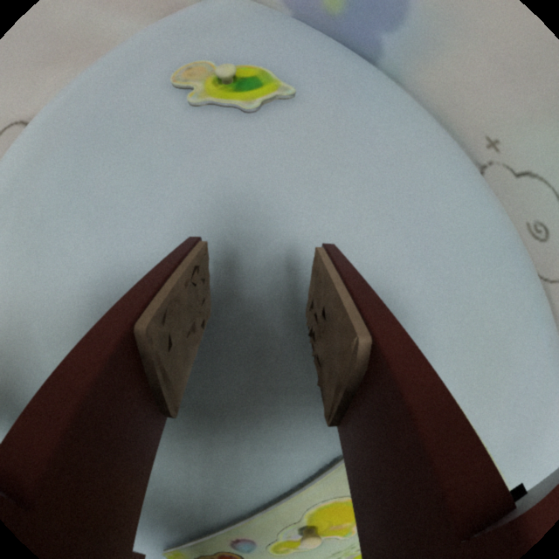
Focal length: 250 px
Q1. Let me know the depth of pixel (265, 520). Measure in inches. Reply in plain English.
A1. Pixel (265, 520) is at a depth of 3.8 inches.

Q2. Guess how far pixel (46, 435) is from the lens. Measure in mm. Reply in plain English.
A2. From the lens, pixel (46, 435) is about 13 millimeters away.

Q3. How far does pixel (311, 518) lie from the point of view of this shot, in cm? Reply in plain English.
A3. The z-distance from the camera to pixel (311, 518) is 9.7 centimeters.

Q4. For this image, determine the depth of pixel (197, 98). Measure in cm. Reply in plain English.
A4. The distance from the camera to pixel (197, 98) is 11.5 centimeters.

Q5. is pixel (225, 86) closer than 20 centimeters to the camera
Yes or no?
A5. yes

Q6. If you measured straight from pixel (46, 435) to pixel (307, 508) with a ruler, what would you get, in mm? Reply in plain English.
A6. Going straight from pixel (46, 435) to pixel (307, 508) covers 144 millimeters.

